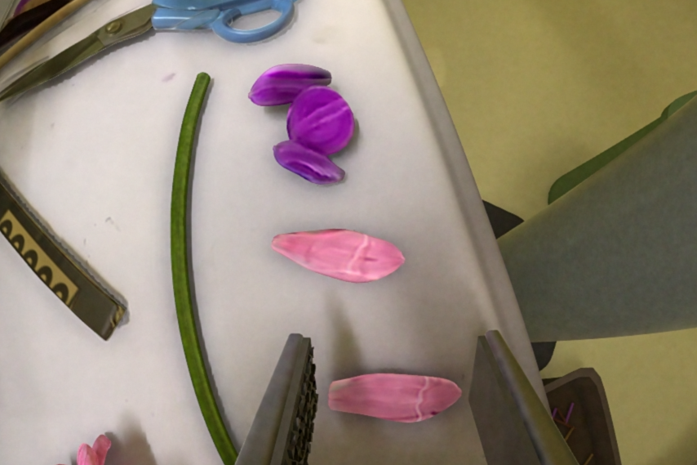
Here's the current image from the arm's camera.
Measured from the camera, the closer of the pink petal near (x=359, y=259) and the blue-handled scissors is the pink petal.
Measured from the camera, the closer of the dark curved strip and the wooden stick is the dark curved strip.
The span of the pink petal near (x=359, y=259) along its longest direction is 5 centimeters.
